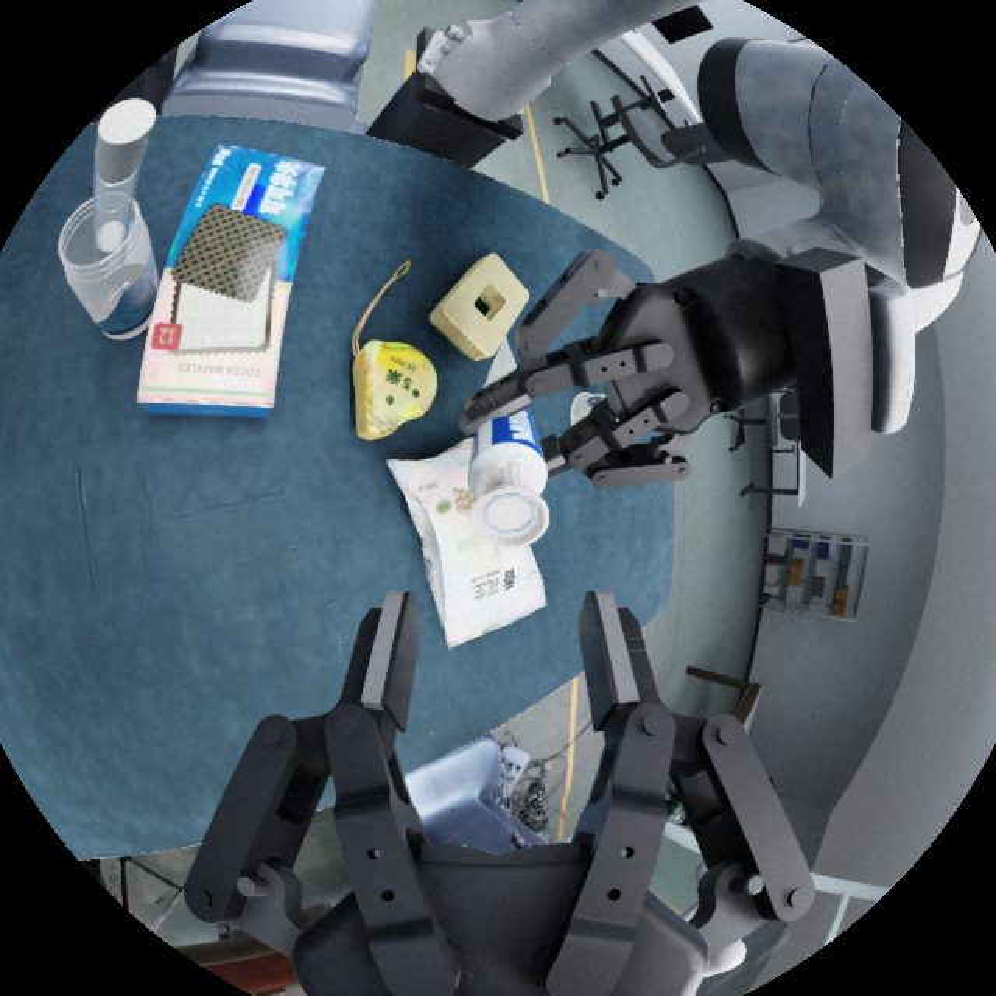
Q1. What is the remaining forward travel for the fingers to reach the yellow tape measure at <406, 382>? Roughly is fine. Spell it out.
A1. Twenty-two centimetres

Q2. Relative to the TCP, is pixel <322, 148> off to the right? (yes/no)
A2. No

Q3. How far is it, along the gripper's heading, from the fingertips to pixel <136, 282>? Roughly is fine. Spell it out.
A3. Eleven centimetres

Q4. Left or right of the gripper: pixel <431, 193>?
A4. Left

